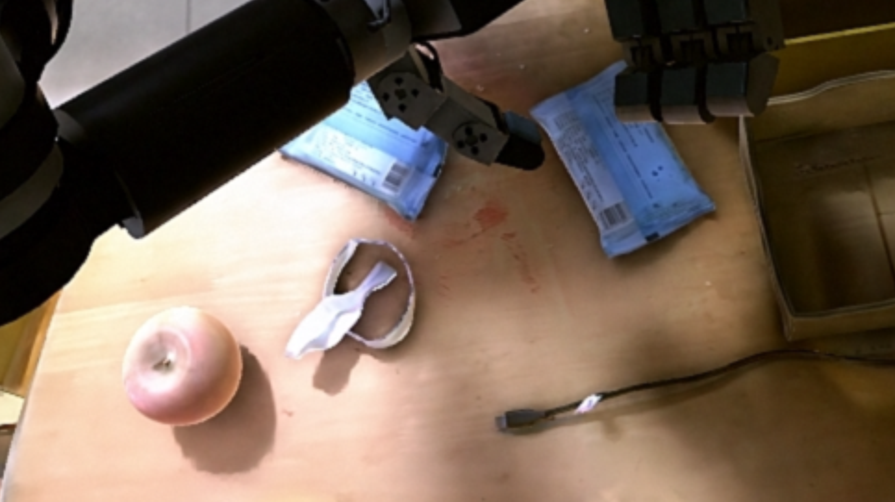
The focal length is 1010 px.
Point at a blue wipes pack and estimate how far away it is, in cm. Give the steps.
Position in the image: (608, 160)
Edge pixels: (581, 83), (664, 237)
Span in pixels = sqrt((664 - 581)**2 + (237 - 83)**2) = 175 px
Real span ~ 12.3 cm
Depth = focal length * real span / span in pixels = 1010 * 12.3 / 175 = 71.0 cm
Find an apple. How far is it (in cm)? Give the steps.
Position in the image: (197, 356)
Edge pixels: (140, 327), (222, 409)
Span in pixels = sqrt((222 - 140)**2 + (409 - 327)**2) = 116 px
Real span ~ 7.4 cm
Depth = focal length * real span / span in pixels = 1010 * 7.4 / 116 = 64.4 cm
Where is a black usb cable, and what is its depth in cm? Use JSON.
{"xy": [503, 421], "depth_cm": 64.5}
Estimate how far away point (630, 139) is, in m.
0.669
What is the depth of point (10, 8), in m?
0.340
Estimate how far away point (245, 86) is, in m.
0.332
